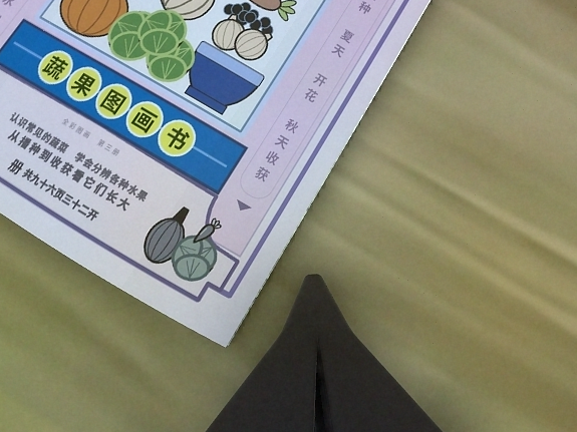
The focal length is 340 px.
Tell me the sideways distance I'd have to cover to line up with the spot at pixel 66,179. (Unit: cm)
=> 7.5 cm to the left.
What lateral correction lines the TCP up with the spot at pixel 99,108 in cm?
=> 6.7 cm to the left.
In the gripper's frame, what is the left/right and up/down move toward the spot at pixel 496,165 in cm?
=> 6.5 cm to the right, 3.0 cm up.
How far must the jaws travel forward to reach the level of the spot at pixel 66,179 in cm?
=> Approx. 1.5 cm.
In gripper-forward terms, how far away is the spot at pixel 99,108 from the tips in cm?
=> Approx. 2.8 cm.
How far ahead, along the approach direction, is the spot at pixel 496,165 from the gripper fingers in cm?
=> Approx. 2.7 cm.
